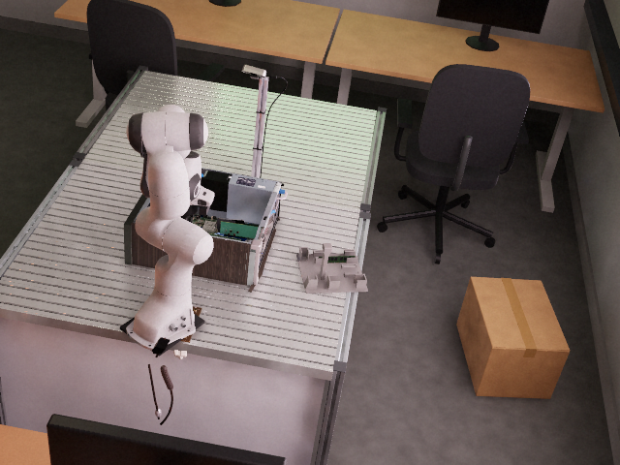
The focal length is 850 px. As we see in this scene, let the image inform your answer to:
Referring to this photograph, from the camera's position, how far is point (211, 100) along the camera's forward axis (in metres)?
3.902

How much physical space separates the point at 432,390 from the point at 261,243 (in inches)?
52.31

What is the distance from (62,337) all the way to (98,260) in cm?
29.2

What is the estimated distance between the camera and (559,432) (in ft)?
11.860

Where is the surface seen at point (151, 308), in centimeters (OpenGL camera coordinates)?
(-48.2, -23.1, -259.1)

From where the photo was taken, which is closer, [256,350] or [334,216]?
[256,350]

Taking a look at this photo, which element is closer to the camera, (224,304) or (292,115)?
(224,304)

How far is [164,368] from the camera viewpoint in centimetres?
240.0

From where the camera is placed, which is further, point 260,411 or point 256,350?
point 260,411

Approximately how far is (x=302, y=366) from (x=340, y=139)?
140.8 cm

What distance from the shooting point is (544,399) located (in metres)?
3.760

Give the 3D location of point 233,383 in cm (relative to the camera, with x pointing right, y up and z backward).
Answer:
(-25.0, -49.5, -279.7)

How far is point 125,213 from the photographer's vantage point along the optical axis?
3140 mm

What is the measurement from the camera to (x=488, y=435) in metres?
3.558

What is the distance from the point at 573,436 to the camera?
3.607 m

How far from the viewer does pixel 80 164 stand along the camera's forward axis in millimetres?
3366

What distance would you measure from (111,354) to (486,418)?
167.8 centimetres
